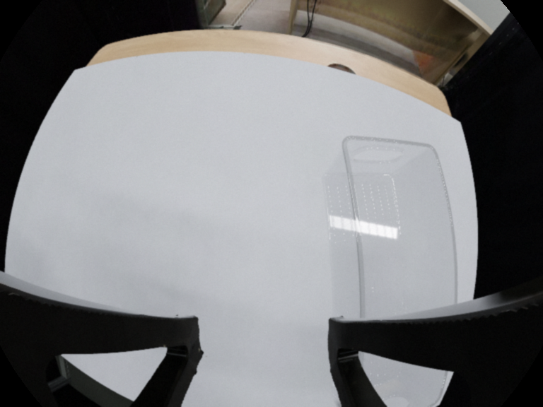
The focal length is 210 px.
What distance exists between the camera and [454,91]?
2.486ft

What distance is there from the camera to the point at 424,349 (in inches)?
0.74

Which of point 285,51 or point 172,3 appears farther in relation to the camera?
point 172,3

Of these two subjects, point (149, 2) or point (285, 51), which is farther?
point (149, 2)

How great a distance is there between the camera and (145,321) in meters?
0.03

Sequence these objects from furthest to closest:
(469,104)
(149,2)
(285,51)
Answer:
1. (469,104)
2. (149,2)
3. (285,51)

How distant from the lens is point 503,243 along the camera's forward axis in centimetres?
65.1

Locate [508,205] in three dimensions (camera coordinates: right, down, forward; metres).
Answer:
(1.323, 0.014, 0.635)

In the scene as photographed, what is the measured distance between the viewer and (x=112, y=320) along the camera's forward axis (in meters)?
0.03

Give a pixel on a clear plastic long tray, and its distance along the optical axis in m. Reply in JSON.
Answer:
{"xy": [378, 261], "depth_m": 0.194}

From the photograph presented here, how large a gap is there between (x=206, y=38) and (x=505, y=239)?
1559 millimetres

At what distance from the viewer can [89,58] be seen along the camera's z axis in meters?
0.72

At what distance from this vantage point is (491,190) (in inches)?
30.43

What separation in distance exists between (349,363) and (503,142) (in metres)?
1.52

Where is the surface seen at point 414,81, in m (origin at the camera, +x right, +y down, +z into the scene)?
(0.281, -0.240, 0.299)

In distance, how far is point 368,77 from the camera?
0.28 metres

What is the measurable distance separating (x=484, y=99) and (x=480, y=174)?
0.56 metres
